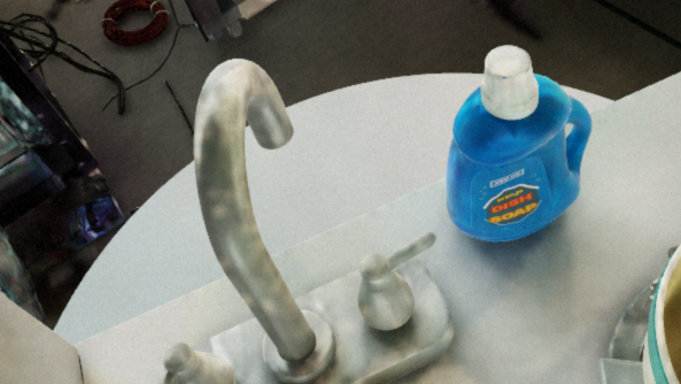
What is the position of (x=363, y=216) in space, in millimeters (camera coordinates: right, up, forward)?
(14, -15, 421)

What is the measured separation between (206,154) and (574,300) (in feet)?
0.702

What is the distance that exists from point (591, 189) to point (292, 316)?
19.2 centimetres

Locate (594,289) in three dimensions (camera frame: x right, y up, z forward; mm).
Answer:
(133, -51, 369)

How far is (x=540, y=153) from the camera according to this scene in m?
0.332

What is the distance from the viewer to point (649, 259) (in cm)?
37.2

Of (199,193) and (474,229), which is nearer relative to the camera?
(199,193)

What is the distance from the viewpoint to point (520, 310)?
1.216 ft

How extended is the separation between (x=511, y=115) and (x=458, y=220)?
0.084 meters

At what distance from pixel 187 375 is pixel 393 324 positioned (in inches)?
3.97

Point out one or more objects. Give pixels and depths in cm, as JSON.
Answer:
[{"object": "blue bottle", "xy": [493, 167], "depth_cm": 33.1}]

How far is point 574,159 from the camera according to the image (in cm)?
36.8

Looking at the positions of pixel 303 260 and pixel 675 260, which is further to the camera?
pixel 303 260

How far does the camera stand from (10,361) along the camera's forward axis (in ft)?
1.080

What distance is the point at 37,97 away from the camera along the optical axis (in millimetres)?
1671

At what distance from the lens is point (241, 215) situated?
267 millimetres

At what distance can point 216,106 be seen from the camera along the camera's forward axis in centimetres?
26.6
